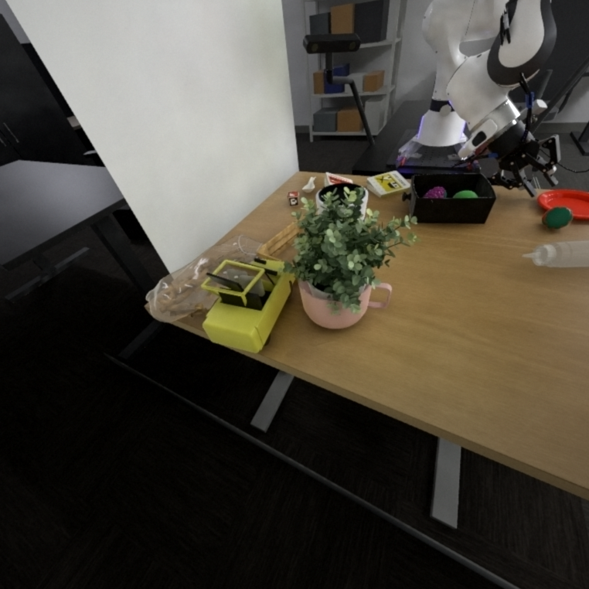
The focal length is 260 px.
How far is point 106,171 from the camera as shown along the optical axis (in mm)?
1425

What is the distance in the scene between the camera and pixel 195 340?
1.462 m

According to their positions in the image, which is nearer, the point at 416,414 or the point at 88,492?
the point at 416,414

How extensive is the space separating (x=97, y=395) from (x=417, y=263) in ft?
5.071

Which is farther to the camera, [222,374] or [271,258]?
[222,374]

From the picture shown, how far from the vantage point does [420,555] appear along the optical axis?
783 mm

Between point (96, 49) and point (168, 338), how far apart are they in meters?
1.338

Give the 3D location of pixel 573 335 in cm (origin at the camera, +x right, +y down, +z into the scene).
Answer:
(42.3, 6.2, 39.4)

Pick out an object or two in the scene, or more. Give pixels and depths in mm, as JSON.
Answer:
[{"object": "white book", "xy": [394, 184], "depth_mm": 779}, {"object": "toy strawberry", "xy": [552, 217], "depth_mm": 558}, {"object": "yellow toy", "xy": [250, 309], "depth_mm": 417}, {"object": "potted artificial plant", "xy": [328, 264], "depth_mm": 364}, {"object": "squeeze bottle", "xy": [571, 255], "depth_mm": 459}]

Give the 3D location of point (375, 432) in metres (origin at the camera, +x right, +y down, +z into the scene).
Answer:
(0.320, 0.546, 1.030)

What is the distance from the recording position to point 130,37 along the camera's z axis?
0.416 metres

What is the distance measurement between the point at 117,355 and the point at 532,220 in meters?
1.823

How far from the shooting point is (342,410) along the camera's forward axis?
1.103 m

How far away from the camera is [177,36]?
0.480 metres

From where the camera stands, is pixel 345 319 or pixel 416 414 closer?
pixel 416 414

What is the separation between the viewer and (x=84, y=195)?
3.921 ft

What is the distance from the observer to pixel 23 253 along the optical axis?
34.65 inches

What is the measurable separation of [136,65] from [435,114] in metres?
0.948
